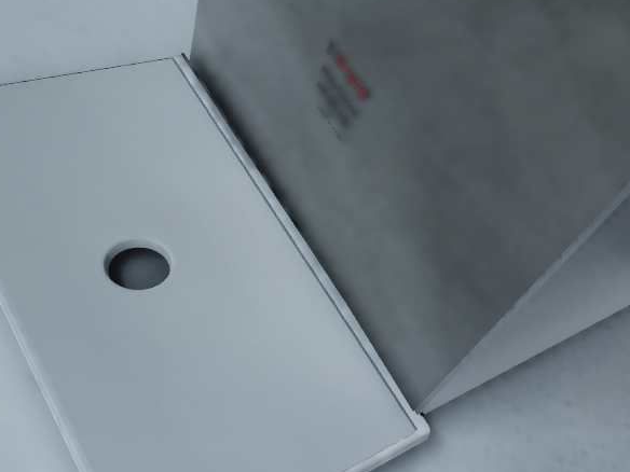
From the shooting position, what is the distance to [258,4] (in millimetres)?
245

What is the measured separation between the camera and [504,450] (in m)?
0.255

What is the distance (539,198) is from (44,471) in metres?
0.161

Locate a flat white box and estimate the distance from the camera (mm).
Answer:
(103, 290), 228 mm

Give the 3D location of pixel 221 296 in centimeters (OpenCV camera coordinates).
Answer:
(-3.0, 2.0, 23.7)

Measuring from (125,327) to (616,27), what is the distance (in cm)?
15.8

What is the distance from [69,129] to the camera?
0.859 feet

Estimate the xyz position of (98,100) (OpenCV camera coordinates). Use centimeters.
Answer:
(-7.9, -4.9, 27.4)

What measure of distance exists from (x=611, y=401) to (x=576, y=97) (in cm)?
17.8

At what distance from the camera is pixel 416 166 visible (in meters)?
0.195

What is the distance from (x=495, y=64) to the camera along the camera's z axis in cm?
16.1

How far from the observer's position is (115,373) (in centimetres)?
21.2

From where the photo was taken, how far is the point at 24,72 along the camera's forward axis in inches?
11.93

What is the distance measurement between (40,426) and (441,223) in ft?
0.446

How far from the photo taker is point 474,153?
6.87 inches

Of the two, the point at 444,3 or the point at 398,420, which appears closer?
the point at 444,3

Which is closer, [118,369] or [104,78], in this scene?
[118,369]

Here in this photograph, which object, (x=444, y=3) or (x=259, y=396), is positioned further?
(x=259, y=396)
